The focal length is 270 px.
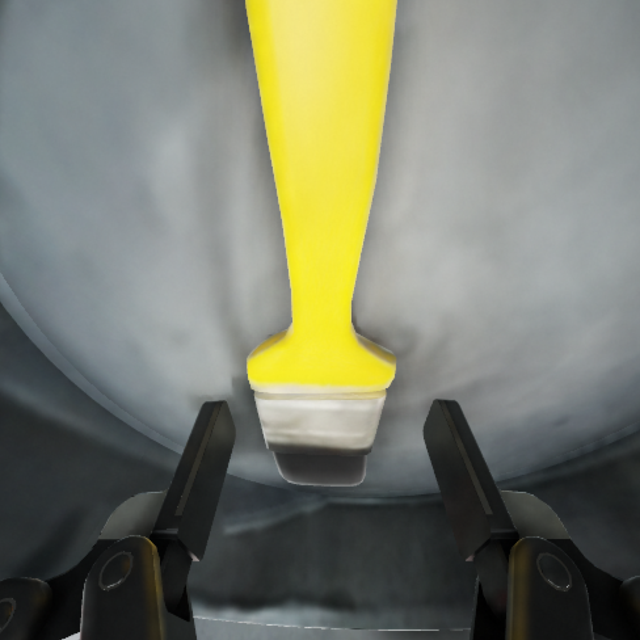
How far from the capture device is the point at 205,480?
0.08m

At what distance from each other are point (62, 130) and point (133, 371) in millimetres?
79

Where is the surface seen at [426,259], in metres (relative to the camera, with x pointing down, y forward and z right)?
(-0.017, 0.079, 0.031)

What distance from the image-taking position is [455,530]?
7.6 centimetres

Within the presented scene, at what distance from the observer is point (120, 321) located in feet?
0.31

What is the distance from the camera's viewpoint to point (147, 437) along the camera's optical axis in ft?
0.43

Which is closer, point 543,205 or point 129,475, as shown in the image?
point 543,205

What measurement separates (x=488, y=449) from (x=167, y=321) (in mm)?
158

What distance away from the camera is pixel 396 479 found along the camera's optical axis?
0.16 m

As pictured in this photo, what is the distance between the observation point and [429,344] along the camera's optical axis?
9.7 centimetres

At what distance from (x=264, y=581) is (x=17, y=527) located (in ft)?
0.34

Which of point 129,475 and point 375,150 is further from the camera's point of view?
point 129,475

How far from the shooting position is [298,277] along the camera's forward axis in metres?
0.07

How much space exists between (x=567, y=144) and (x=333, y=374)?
0.08 metres

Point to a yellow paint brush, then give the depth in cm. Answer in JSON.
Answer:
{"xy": [329, 383], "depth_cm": 8.9}

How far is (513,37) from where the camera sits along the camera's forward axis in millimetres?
53

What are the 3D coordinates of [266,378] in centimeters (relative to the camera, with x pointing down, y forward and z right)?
(1.9, 8.9, -1.7)

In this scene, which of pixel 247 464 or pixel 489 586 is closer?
pixel 489 586
